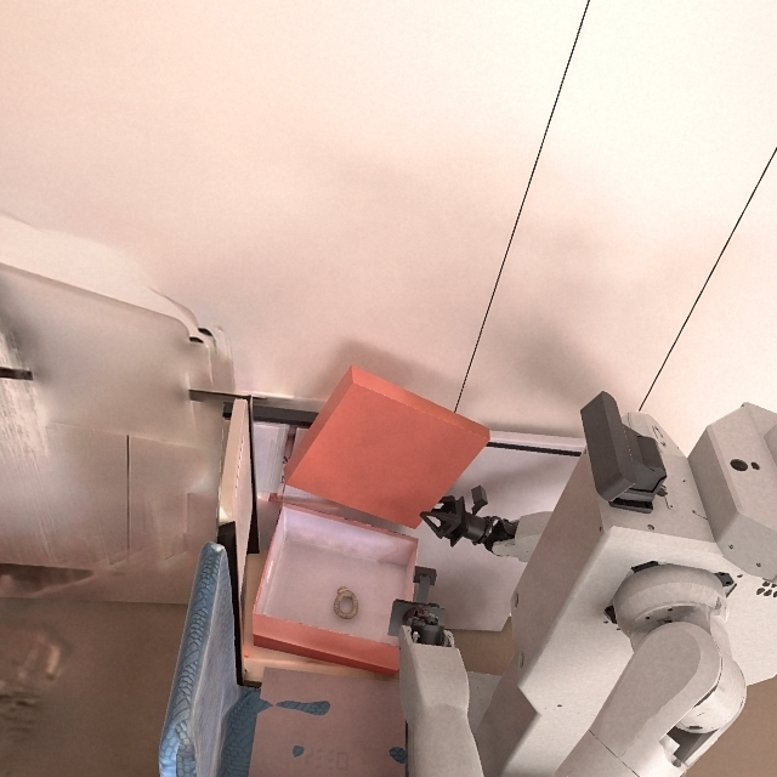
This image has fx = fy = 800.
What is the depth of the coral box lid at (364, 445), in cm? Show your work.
Real span ≈ 32.9 cm
Opposite edges: (313, 422), (451, 485)
Span in the image = √((451 - 313)² + (485 - 422)²) = 152 px
Distance = focal length × real span / span in the image = 800 × 32.9 / 152 = 173.2 cm
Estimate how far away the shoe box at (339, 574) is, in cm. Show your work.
Real span ≈ 32.4 cm
Opposite edges: (321, 660), (351, 519)
Span in the image = √((351 - 321)² + (660 - 519)²) = 144 px
Distance = focal length × real span / span in the image = 800 × 32.4 / 144 = 180.0 cm
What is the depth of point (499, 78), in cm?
133.0
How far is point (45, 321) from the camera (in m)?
1.58
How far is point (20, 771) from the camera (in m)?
1.83
